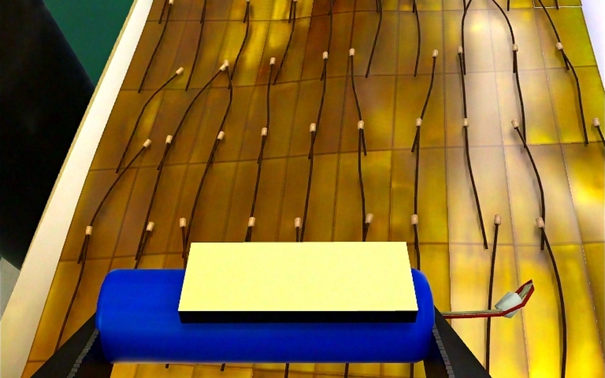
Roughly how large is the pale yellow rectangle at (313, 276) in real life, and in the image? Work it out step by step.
Physical span ≈ 4.4 cm
Endpoints: (185, 276), (411, 276)
Span in pixels = 411 − 185 = 226 px
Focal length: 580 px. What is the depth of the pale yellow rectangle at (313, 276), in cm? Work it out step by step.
Depth = focal length × physical span / span in pixels = 580 × 4.4 / 226 = 11.3 cm
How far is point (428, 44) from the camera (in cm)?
28.8
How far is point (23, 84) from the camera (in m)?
0.309
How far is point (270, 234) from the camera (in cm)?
23.9
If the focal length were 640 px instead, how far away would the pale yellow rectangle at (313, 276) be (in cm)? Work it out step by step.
Depth = focal length × physical span / span in pixels = 640 × 4.4 / 226 = 12.5 cm
